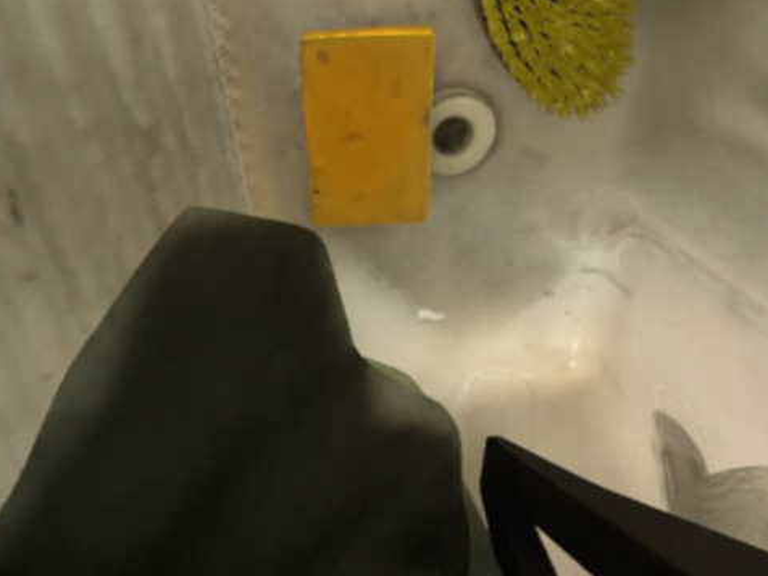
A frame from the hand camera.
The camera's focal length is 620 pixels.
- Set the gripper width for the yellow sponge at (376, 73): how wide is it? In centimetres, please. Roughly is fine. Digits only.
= 7
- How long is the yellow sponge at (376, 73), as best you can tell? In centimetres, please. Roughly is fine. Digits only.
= 11
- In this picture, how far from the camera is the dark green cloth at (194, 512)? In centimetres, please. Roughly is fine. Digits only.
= 9
